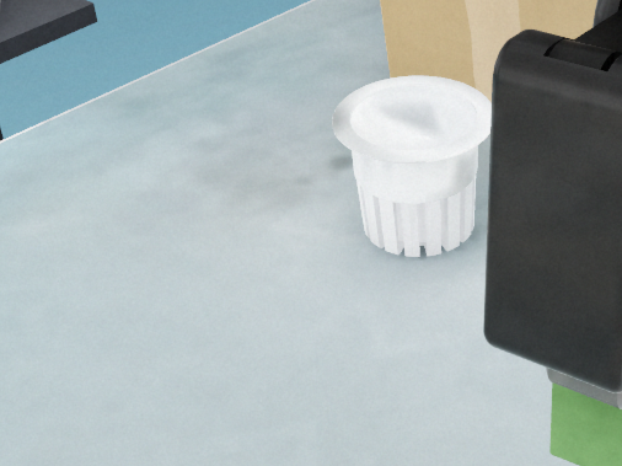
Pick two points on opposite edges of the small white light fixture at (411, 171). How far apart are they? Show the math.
Real size ≈ 7.8 cm
Endpoints: (411, 76), (411, 256)
Size in pixels = 256 - 76 = 180 px
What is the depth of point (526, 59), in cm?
18.7
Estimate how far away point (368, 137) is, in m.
0.497
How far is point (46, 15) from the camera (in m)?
0.698
